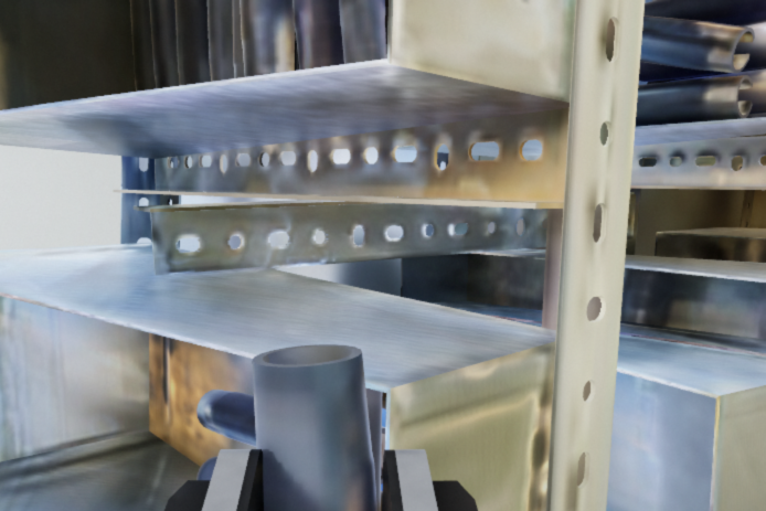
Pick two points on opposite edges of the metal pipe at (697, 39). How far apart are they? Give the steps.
Actual span ~ 2.4 cm
Edges: (694, 69), (699, 21)
Span in pixels = sqrt((699 - 694)**2 + (69 - 21)**2) = 48 px
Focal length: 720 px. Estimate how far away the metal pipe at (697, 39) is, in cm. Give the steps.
Distance = focal length * actual span / span in pixels = 720 * 2.4 / 48 = 36.0 cm
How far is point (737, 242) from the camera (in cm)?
70.6
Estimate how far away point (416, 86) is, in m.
0.188
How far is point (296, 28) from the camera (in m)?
0.259
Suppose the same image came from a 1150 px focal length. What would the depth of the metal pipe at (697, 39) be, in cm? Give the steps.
Distance = focal length * actual span / span in pixels = 1150 * 2.4 / 48 = 57.5 cm
